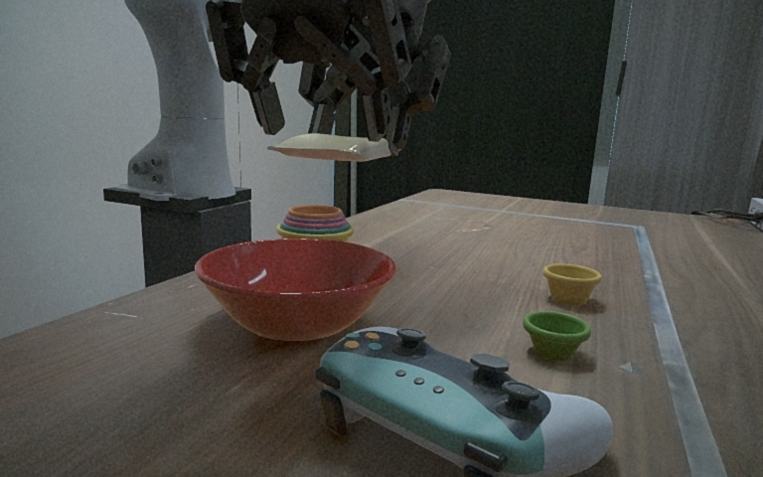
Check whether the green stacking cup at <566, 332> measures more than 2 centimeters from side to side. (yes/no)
Yes

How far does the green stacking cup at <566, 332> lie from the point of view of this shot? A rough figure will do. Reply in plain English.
Along the camera's viewing axis, the green stacking cup at <566, 332> is 42 centimeters out.

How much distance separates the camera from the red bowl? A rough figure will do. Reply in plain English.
The z-distance from the camera to the red bowl is 49 centimeters.

